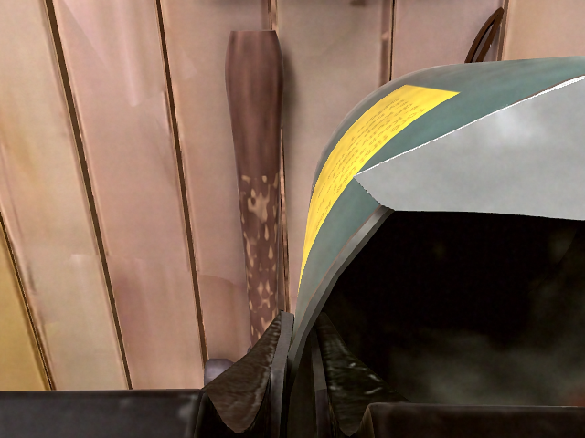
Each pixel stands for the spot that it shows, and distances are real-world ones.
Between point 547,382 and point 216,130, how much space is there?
274mm

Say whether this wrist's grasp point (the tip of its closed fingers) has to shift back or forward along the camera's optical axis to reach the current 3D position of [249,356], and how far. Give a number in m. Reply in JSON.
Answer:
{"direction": "back", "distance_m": 0.038}

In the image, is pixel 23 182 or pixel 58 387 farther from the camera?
pixel 58 387

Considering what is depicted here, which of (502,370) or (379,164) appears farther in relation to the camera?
(502,370)

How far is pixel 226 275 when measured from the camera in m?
0.42

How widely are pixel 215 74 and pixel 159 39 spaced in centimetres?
4.6

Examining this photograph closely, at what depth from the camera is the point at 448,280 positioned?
12.00 inches

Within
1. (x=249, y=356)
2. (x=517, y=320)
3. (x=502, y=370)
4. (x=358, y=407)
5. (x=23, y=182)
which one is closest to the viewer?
(x=358, y=407)

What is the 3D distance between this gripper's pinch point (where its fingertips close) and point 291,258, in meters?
0.27

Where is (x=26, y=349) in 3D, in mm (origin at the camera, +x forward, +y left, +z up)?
(456, 254, -125)

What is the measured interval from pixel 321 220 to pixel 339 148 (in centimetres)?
6.7

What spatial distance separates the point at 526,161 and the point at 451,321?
25.1cm

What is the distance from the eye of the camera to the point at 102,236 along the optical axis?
408 millimetres

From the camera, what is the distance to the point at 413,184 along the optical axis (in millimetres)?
83

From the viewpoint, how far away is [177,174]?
0.39 metres

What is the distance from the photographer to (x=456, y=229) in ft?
0.96

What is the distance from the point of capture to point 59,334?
1.470ft

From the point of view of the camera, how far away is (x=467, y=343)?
29.1cm

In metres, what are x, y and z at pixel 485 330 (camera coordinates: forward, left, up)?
(0.298, -0.121, -0.070)

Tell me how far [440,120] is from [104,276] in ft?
1.24

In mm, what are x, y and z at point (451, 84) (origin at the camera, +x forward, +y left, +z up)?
(150, -50, 43)

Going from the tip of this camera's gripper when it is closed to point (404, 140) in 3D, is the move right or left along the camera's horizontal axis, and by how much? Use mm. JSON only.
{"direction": "right", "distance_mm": 26}

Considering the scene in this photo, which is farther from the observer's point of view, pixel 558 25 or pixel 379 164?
pixel 558 25

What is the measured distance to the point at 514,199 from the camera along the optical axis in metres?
0.09

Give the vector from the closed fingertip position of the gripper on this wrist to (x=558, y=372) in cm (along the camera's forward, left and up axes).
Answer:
(9.9, -13.3, -5.1)

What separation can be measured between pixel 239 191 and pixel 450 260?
15.8 centimetres

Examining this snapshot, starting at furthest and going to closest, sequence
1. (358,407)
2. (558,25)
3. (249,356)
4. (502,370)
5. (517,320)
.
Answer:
(558,25)
(517,320)
(502,370)
(249,356)
(358,407)
